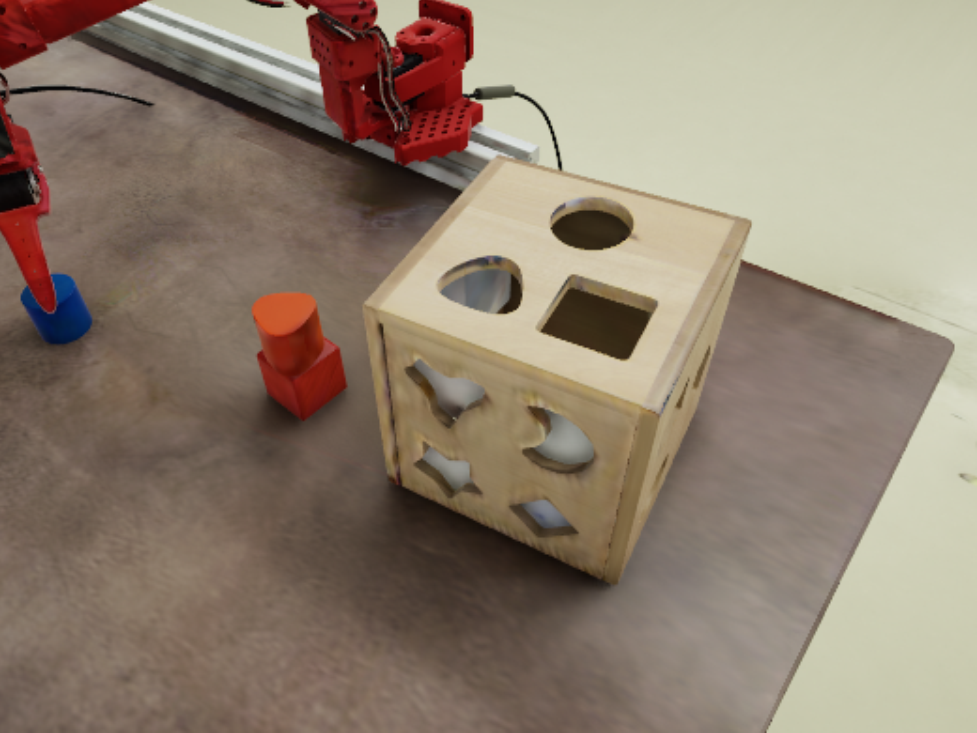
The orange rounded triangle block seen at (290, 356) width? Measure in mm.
37

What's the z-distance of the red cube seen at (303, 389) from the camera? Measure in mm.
483

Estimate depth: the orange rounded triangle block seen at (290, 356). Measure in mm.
461

